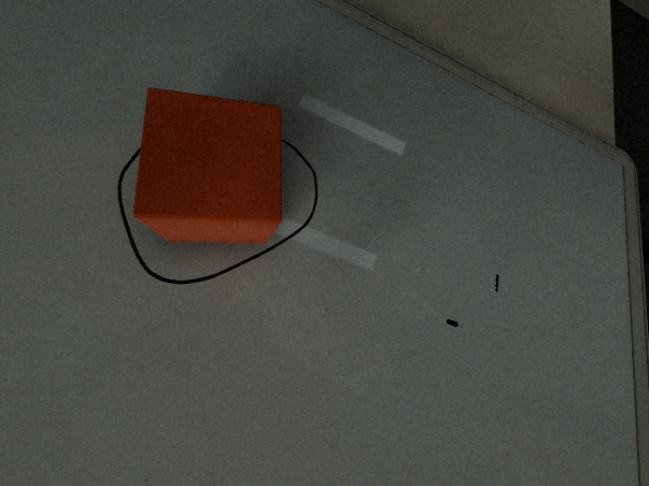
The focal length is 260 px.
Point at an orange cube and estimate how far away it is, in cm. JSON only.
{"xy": [195, 183], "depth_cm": 9.1}
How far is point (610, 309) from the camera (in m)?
0.193
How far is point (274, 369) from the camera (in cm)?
13.1
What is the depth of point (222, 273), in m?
0.135
